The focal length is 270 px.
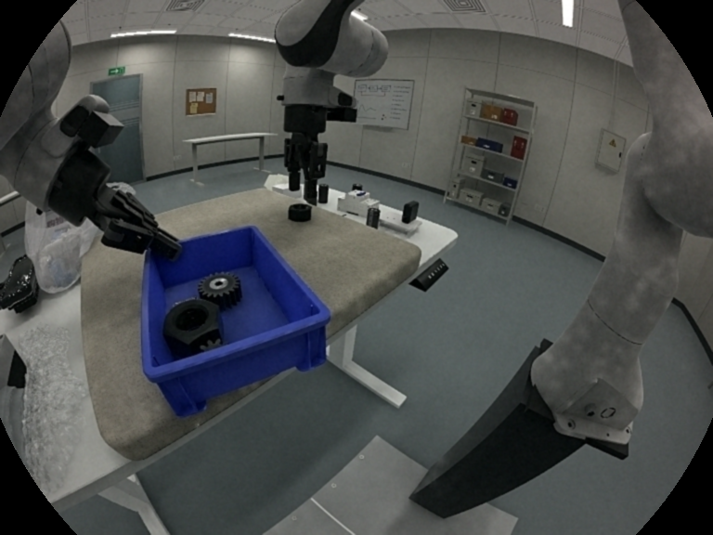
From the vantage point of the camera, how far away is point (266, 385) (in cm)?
26.5

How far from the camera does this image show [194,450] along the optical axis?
670 mm

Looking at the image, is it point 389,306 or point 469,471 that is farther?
point 389,306

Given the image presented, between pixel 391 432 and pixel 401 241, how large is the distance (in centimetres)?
77.8

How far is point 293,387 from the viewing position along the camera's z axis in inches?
39.53

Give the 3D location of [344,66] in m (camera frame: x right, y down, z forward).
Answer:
(-0.016, -0.274, 0.291)

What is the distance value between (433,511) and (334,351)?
732 millimetres

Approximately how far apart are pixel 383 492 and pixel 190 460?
2.191 feet

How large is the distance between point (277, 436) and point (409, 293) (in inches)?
45.78

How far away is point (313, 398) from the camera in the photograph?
3.184ft

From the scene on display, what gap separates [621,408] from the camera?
0.188m

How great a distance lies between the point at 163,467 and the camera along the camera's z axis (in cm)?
57.1

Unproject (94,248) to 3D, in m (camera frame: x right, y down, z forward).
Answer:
(-0.515, -0.037, 0.341)

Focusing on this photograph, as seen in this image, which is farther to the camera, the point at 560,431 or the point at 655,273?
the point at 560,431

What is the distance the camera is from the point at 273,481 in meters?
0.649

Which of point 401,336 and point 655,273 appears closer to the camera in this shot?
point 655,273

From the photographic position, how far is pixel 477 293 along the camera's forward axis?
1.760 metres

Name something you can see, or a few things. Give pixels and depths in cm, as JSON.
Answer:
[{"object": "big gear", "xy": [213, 288], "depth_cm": 26.0}, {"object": "white circuit breaker", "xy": [348, 205], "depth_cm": 70.7}, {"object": "white square block", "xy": [388, 221], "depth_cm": 63.1}, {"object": "blue box", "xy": [292, 313], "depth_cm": 25.5}]
